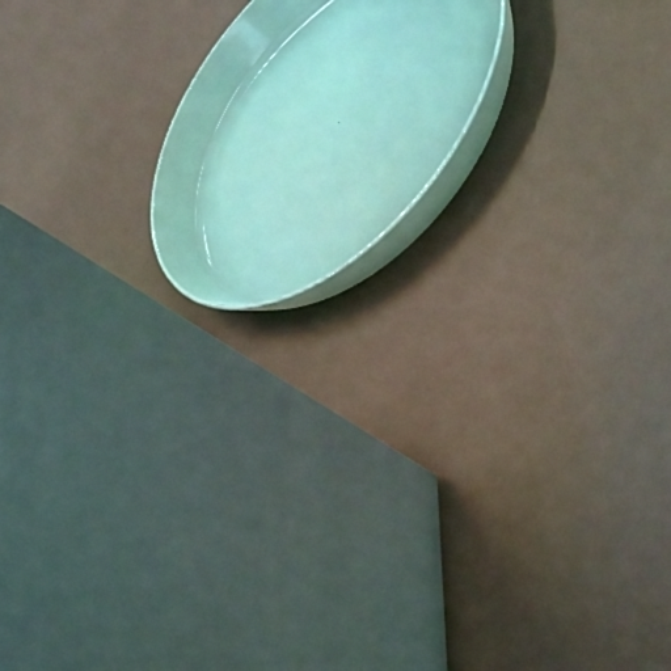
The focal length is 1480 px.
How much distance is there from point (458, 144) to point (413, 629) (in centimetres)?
17.4

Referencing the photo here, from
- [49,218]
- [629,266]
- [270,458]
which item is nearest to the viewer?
[270,458]

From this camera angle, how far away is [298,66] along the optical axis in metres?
0.643

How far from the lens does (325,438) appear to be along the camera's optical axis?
0.437 meters

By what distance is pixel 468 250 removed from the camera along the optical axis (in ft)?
1.712

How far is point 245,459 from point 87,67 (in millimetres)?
435

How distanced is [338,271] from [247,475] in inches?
5.63

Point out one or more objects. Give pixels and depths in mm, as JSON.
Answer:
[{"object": "mint green plate", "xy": [311, 92], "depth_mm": 627}]

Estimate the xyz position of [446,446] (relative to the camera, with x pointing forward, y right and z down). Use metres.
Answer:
(0.486, 0.036, 0.036)

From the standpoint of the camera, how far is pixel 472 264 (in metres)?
0.517

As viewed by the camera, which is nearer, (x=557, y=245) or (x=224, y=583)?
(x=224, y=583)

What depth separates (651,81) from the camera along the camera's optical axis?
499 millimetres

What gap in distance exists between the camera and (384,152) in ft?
1.890

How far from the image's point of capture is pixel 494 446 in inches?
18.58

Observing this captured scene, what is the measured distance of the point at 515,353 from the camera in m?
0.484

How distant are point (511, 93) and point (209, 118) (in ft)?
0.544

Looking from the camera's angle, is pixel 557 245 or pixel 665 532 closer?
pixel 665 532

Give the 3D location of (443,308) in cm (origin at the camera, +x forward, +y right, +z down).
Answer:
(51.7, 3.8, -0.9)
